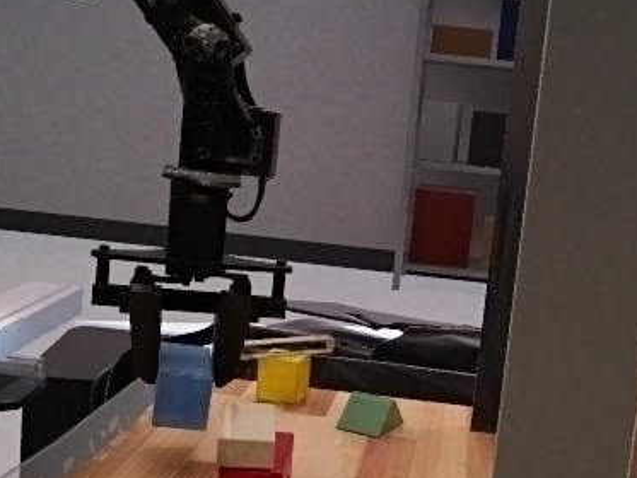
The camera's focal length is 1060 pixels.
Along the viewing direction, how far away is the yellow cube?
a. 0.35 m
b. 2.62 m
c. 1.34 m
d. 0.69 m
d
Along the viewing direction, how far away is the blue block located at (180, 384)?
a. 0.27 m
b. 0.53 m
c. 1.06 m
b
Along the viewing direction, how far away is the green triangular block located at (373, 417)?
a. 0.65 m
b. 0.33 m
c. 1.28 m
a
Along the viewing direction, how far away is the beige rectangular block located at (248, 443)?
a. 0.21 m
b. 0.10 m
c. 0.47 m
c
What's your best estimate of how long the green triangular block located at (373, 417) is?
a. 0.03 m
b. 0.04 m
b
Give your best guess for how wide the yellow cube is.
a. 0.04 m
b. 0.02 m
a
